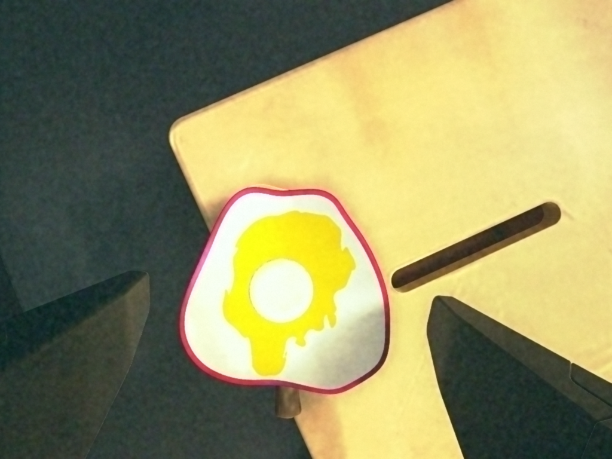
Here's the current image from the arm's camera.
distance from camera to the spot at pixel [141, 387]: 0.25 m.
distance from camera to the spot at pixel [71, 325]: 0.07 m.
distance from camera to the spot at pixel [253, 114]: 0.14 m.
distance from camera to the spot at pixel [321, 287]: 0.12 m.
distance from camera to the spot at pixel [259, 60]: 0.25 m.
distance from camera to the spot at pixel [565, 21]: 0.15 m.
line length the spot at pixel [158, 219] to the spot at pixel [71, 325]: 0.19 m.
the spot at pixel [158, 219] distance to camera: 0.25 m.
